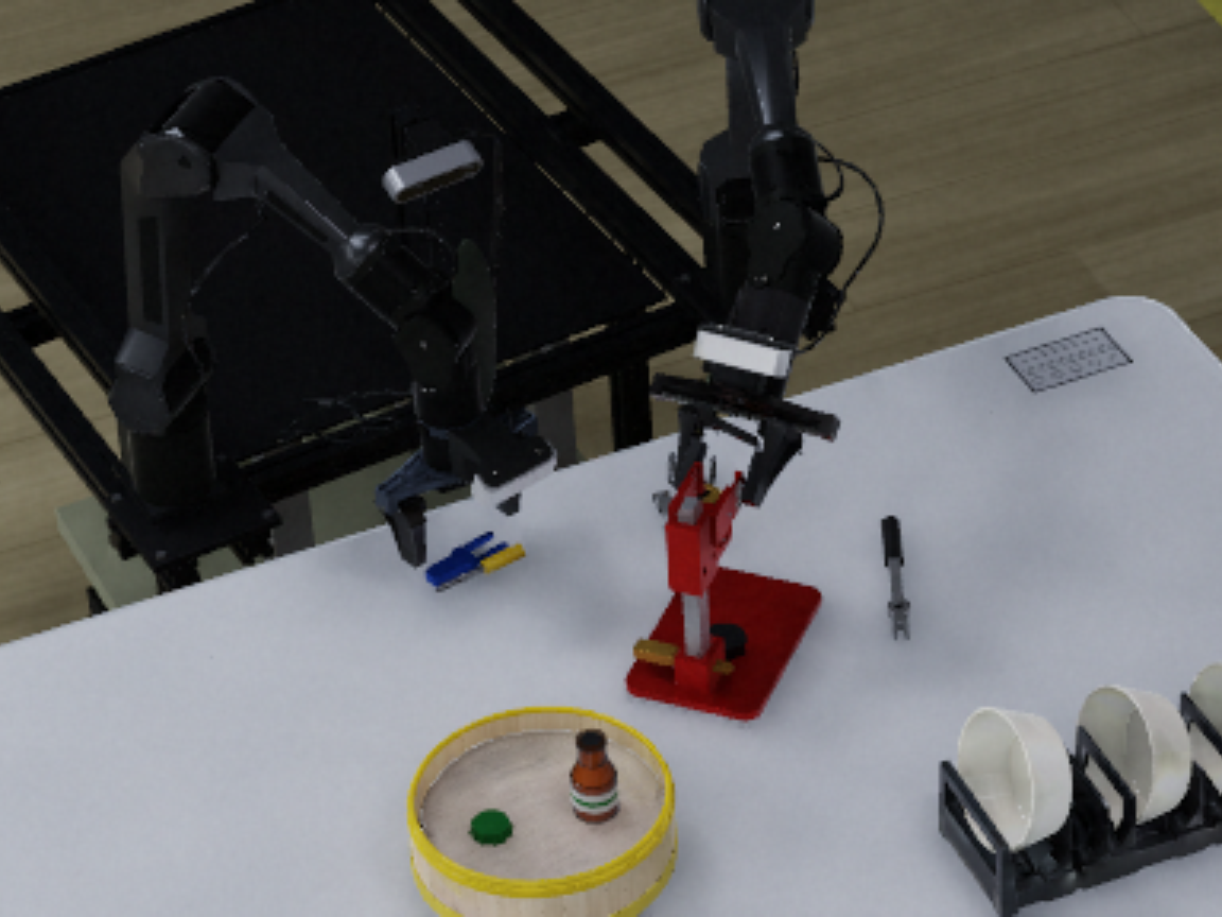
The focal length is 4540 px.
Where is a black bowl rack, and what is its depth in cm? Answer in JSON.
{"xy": [1204, 826], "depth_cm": 357.7}
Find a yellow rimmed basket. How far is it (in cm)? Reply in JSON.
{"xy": [583, 893], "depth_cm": 353.4}
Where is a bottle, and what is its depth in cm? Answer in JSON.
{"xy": [596, 791], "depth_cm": 359.6}
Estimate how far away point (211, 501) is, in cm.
402.3
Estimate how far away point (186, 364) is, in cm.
395.2
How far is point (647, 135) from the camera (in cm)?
445.3
